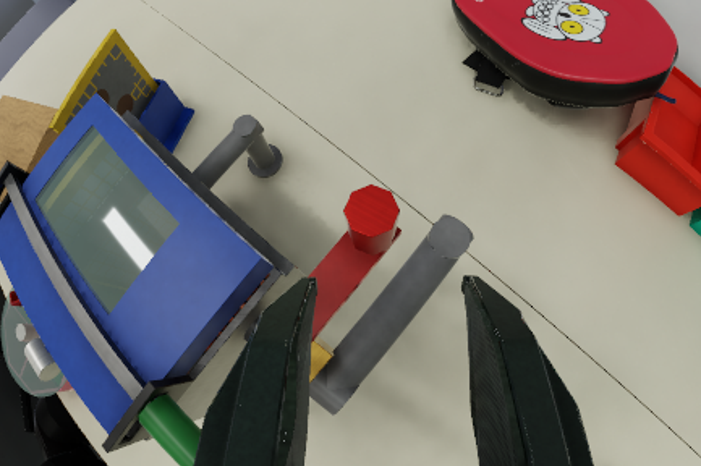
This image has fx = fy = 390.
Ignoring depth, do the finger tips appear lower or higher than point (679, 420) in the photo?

higher

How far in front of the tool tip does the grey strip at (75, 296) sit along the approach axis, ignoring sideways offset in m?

0.016

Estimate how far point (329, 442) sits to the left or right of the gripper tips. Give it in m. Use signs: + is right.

-0.042

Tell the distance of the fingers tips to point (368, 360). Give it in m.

0.085

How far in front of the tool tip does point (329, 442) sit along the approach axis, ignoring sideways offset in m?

0.039

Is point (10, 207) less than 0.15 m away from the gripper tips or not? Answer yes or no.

no

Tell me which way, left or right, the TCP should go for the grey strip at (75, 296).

left

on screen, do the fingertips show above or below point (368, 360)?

above

